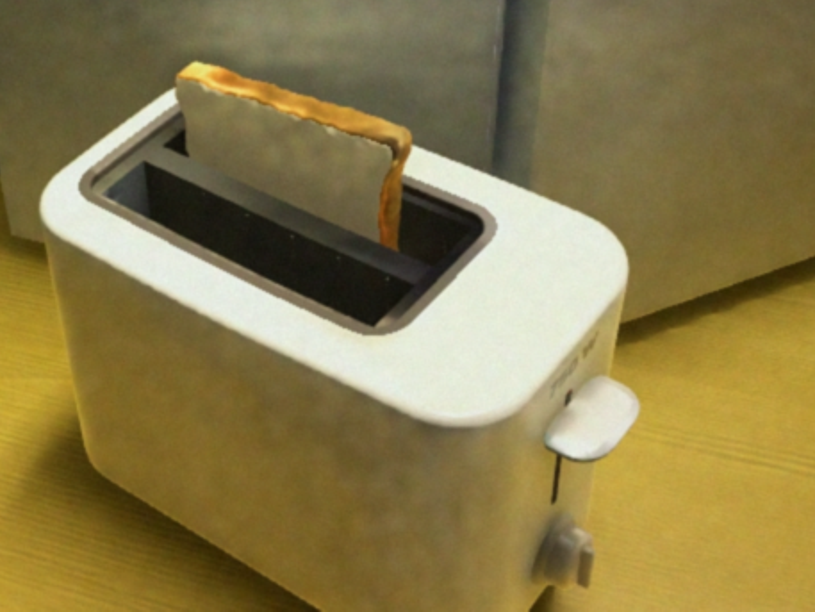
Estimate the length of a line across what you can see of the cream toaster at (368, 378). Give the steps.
Actual size ~ 23.1 cm
Edge pixels: (57, 305), (622, 438)
Apparent size = sqrt((622 - 57)**2 + (438 - 305)**2) = 580 px
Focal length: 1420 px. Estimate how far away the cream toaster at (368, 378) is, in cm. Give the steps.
Depth = focal length * actual size / apparent size = 1420 * 23.1 / 580 = 56.6 cm
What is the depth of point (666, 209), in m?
0.664
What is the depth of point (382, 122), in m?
0.548
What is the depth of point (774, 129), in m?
0.658
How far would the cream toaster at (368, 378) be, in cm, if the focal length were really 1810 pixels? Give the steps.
Depth = focal length * actual size / apparent size = 1810 * 23.1 / 580 = 72.1 cm
